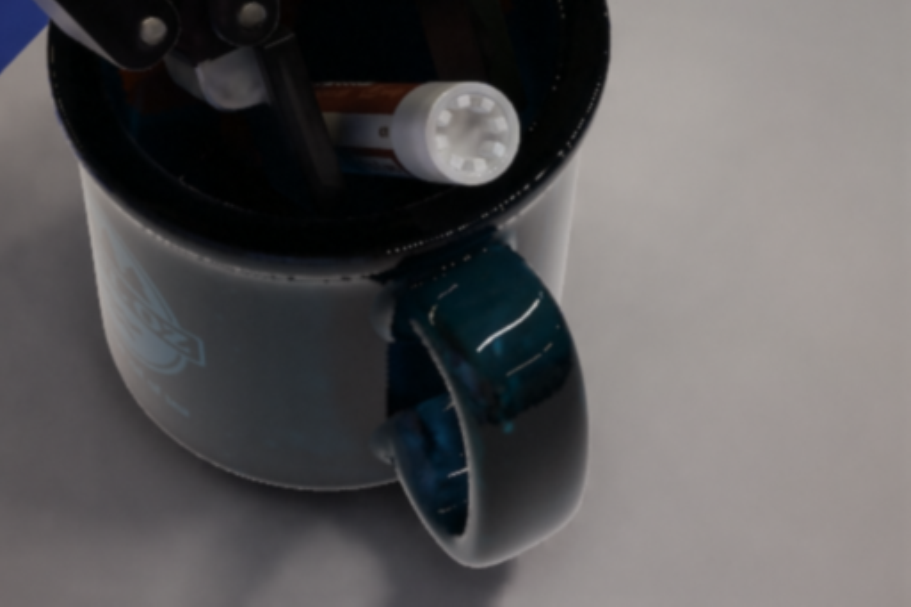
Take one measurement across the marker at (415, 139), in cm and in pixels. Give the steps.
True size ≈ 1.7 cm
Edge pixels: (415, 83), (415, 178)
Size in the image = 178 - 83 = 95 px
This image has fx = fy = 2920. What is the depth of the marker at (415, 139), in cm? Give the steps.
Depth = focal length · true size / size in the image = 2920 · 1.7 / 95 = 52.3 cm
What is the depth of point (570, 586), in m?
0.578
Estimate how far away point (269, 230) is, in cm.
51.5
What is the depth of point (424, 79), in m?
0.612
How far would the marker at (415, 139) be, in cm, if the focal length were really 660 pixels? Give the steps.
Depth = focal length · true size / size in the image = 660 · 1.7 / 95 = 11.8 cm
